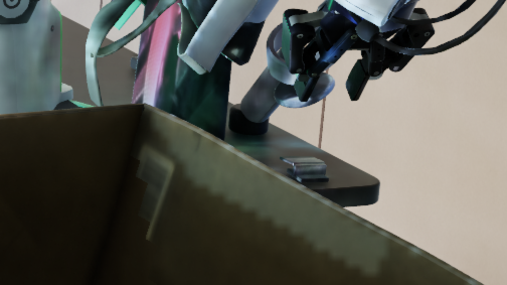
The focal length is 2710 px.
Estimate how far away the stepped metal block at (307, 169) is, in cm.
250.2
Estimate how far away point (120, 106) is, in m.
2.03
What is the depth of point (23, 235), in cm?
201.6
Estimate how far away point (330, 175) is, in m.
2.49
